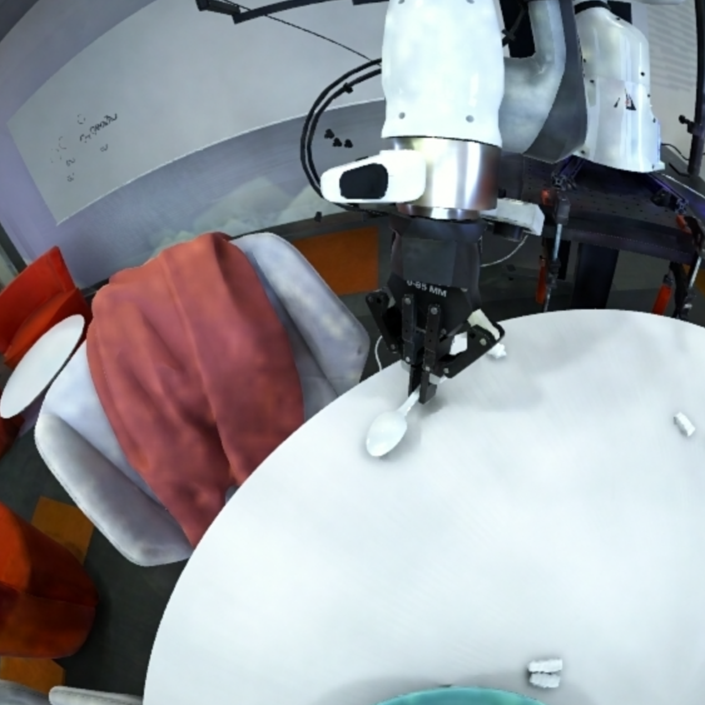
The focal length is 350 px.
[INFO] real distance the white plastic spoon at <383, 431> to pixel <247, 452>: 29.7cm
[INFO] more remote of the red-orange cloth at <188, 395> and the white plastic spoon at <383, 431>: The red-orange cloth
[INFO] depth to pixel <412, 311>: 28.4cm
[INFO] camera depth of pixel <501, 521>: 24.8cm
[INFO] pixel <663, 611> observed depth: 14.5cm
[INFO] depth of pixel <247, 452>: 51.5cm
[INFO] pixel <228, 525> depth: 29.7cm
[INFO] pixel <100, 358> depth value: 39.4cm
